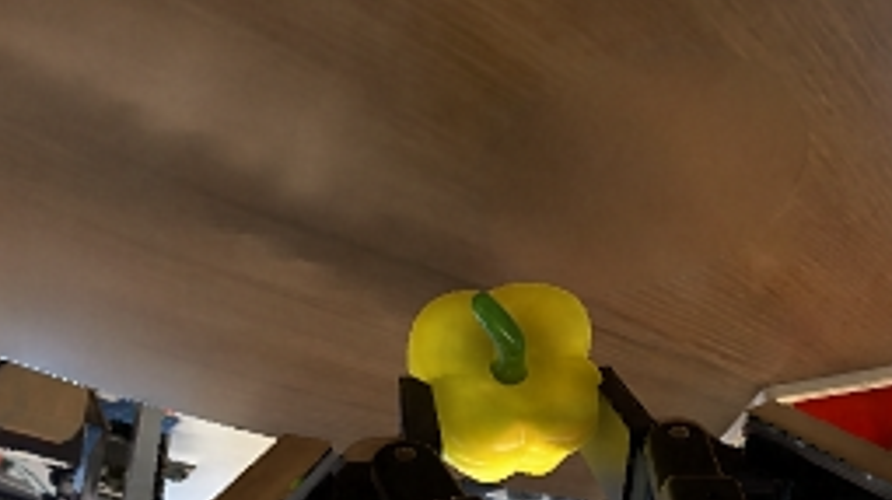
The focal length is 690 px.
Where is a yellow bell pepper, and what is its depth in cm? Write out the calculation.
Location: (526, 386)
Opposite edges: (434, 392), (597, 367)
Span in the image = sqrt((597 - 434)**2 + (392 - 367)**2) = 165 px
True span ~ 3.8 cm
Depth = focal length * true span / span in the image = 690 * 3.8 / 165 = 15.9 cm
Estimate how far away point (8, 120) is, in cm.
16.9
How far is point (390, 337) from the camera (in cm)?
25.8
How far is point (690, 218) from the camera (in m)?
0.208
